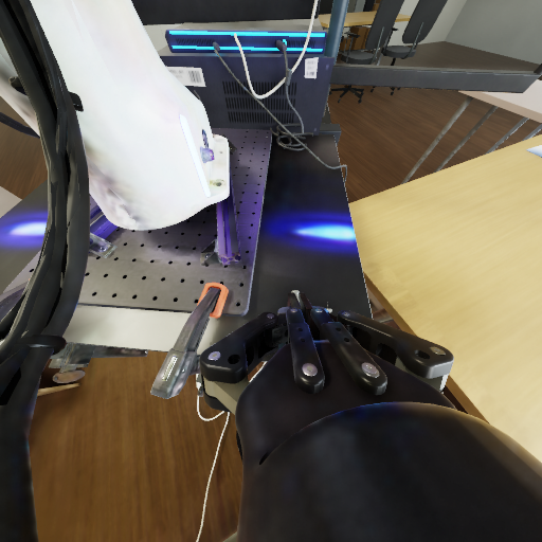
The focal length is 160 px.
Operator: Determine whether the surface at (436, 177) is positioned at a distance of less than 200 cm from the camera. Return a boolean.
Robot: True
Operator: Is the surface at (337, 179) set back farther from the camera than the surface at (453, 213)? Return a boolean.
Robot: False
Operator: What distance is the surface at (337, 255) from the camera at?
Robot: About 24.0 cm from the camera.
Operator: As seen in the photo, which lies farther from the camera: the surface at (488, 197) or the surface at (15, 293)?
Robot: The surface at (488, 197) lies farther out.
